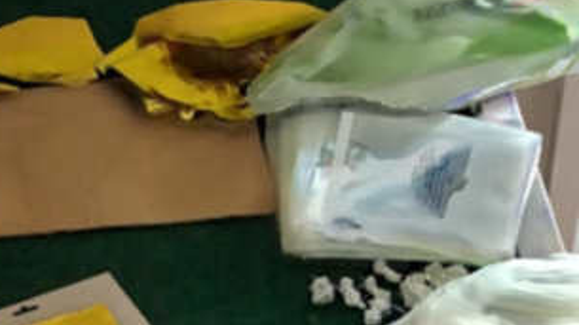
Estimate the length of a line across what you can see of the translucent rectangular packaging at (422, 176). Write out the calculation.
Physical size ≈ 19.0 cm
Edges: (332, 160), (517, 193)
Size in the image = √((517 - 332)² + (193 - 160)²) = 188 px
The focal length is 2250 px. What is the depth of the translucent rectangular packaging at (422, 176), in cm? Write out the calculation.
Distance = focal length · physical size / size in the image = 2250 · 19.0 / 188 = 227.4 cm
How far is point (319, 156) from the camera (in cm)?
233.7
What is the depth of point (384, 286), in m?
2.23
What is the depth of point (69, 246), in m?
2.28
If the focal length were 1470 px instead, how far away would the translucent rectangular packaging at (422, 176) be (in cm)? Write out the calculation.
Distance = focal length · physical size / size in the image = 1470 · 19.0 / 188 = 148.6 cm
